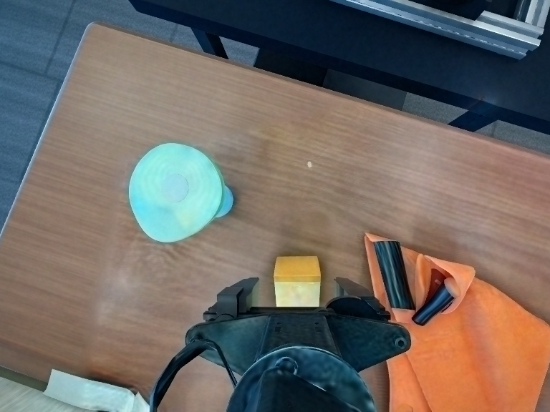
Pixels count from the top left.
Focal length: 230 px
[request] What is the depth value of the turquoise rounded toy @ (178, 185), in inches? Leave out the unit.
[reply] 5.7
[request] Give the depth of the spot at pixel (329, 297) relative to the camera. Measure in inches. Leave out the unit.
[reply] 8.1
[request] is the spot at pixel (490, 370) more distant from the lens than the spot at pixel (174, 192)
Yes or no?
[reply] Yes
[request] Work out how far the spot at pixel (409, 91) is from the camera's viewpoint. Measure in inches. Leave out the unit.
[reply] 9.9
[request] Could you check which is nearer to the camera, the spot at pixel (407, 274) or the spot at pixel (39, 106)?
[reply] spot at pixel (407, 274)
